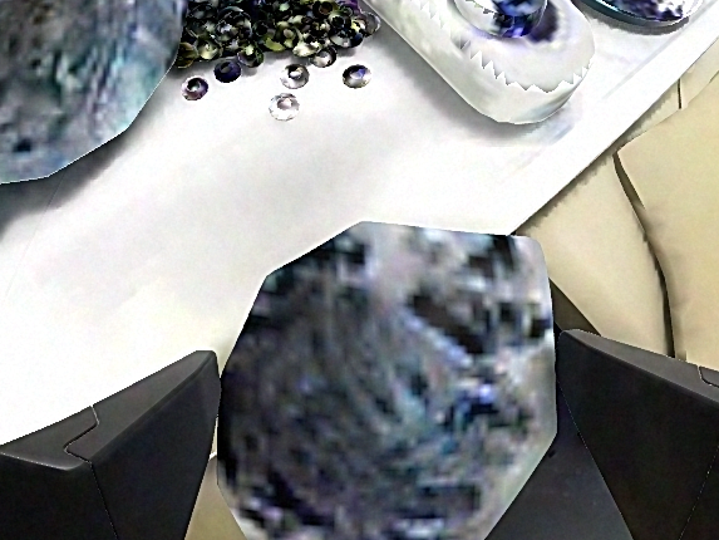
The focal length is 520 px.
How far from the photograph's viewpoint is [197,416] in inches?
3.52

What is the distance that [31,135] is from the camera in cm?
12.0

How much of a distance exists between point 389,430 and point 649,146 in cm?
37.8

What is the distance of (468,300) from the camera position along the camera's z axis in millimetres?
114

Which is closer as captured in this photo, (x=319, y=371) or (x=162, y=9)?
(x=319, y=371)

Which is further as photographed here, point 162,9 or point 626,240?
point 626,240

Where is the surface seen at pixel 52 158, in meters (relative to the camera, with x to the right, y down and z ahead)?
(-0.085, -0.029, 0.125)

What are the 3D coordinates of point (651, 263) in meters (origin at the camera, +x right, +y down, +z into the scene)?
(0.228, -0.001, 0.366)

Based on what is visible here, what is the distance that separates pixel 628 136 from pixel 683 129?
0.05 m

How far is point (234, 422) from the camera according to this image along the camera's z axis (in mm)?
108

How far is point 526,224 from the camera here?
1.266 ft

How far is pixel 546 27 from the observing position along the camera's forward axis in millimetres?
143

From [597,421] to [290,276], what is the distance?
0.235 ft

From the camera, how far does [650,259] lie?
367 millimetres

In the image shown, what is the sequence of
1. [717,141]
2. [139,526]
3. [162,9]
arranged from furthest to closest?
[717,141] → [162,9] → [139,526]

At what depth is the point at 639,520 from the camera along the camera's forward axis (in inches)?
3.04

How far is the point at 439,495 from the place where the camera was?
0.349 ft

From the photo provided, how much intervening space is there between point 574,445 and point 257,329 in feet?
2.98

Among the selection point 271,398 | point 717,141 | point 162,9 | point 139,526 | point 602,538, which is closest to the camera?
point 139,526

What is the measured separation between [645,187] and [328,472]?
0.36m

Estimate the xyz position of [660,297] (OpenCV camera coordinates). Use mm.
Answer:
(232, 25, 360)

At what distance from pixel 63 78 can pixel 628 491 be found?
16.7cm
